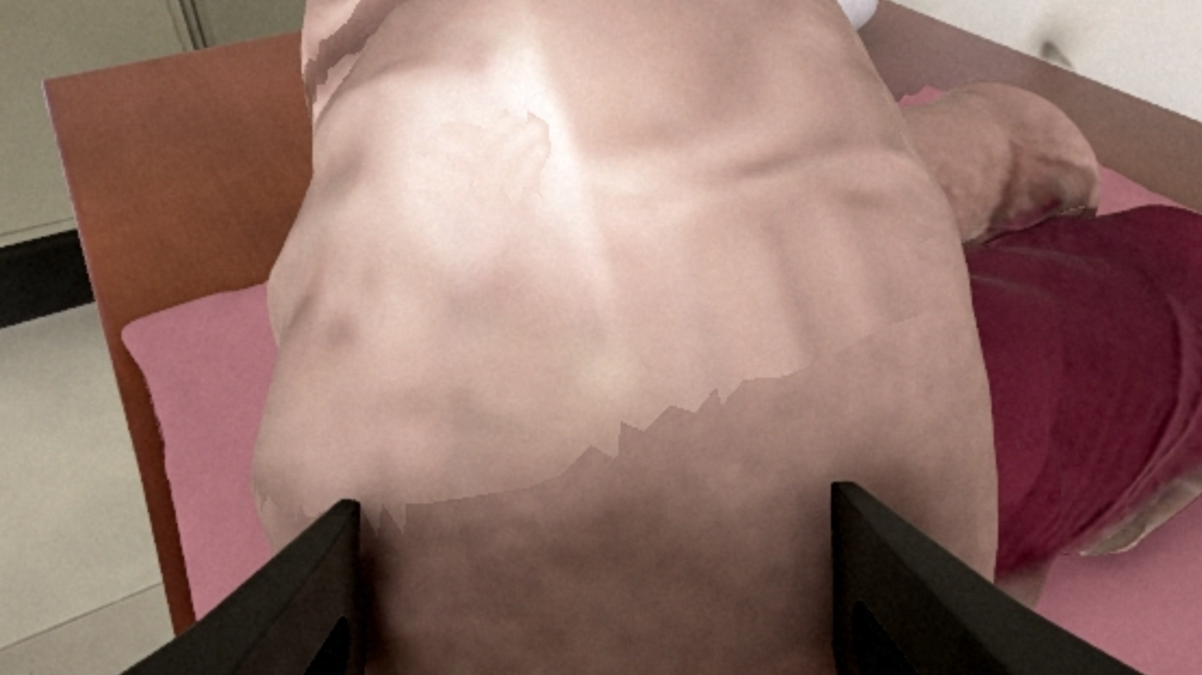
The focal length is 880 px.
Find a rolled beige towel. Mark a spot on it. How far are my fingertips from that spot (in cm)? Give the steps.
Where the fingertips would meet: at (596, 526), depth ≈ 11.5 cm
Rolled beige towel: at (591, 215), depth ≈ 12.5 cm
Ahead = object depth − fingertip depth = 12.5 − 11.5 = 1.0 cm
Right of the fingertips ≈ -0.1 cm
Down from the fingertips ≈ -4.2 cm
Distance = √(ahead² + right² + down²) = √(1.0² + (-0.1)² + (-4.2)²) = 4.3 cm
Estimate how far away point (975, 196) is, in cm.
40.9
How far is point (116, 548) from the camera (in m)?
1.356
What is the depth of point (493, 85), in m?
0.127
